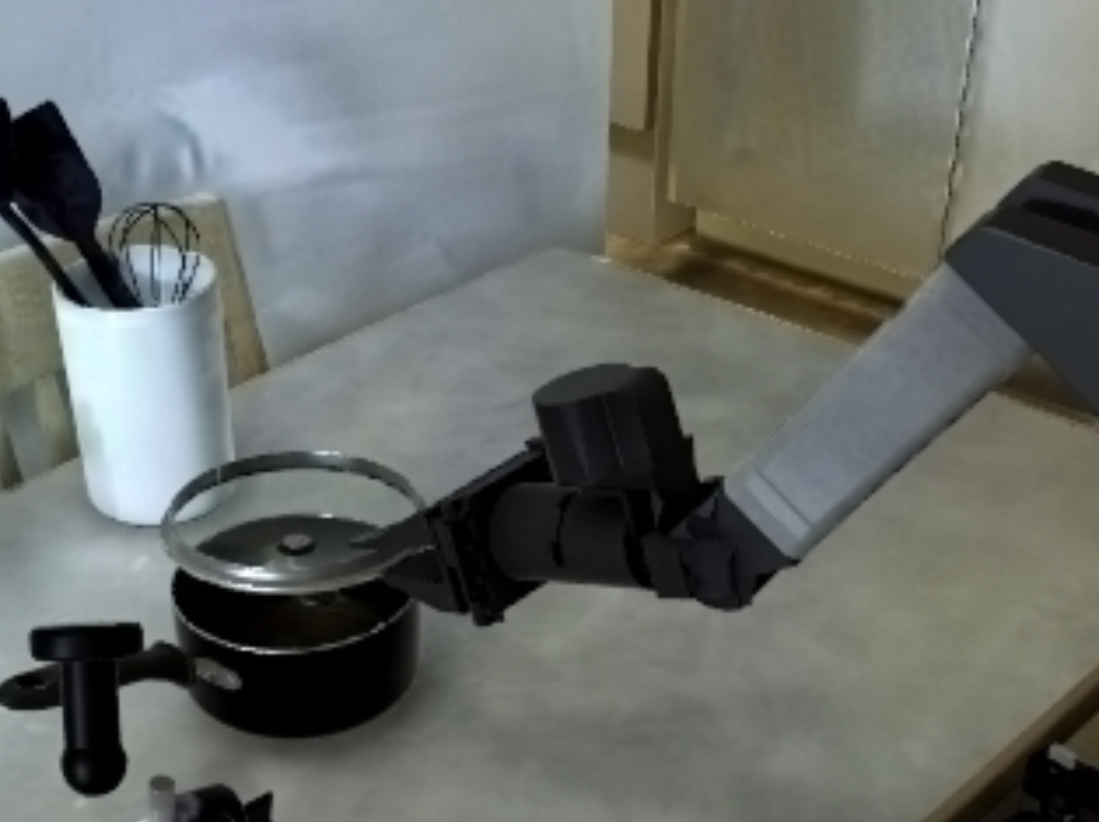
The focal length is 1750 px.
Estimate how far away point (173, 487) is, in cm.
132.6
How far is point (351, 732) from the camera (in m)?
1.137
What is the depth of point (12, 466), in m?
1.462
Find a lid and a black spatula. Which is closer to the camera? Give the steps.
Lid: at (316, 508), depth ≈ 115.6 cm
Black spatula: at (50, 166), depth ≈ 129.5 cm
Compare the depths: 115.6 < 129.5
Closer to the camera: lid
